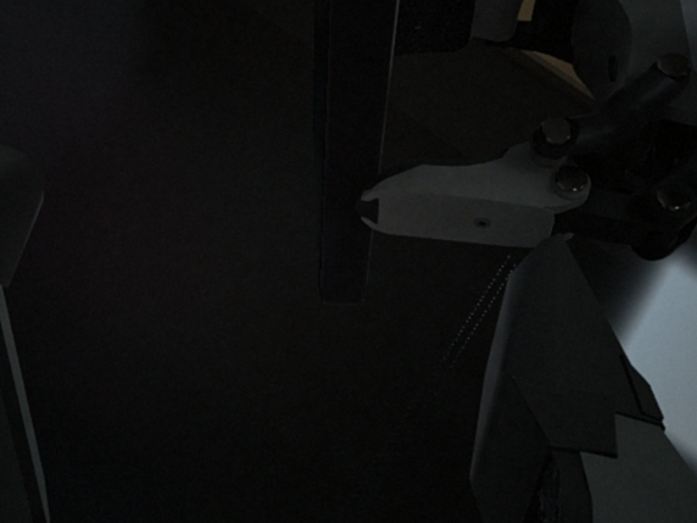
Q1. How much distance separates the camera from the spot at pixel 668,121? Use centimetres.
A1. The camera is 27.1 centimetres from the spot at pixel 668,121.

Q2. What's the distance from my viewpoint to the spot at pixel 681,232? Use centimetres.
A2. It's about 26.4 centimetres away.

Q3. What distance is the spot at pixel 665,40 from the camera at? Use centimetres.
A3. The depth is 26.6 centimetres.

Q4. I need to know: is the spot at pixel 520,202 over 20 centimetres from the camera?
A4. Yes

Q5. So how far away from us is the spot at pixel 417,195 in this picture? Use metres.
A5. 0.252 metres from the camera.

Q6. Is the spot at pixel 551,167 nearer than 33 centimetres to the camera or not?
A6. Yes

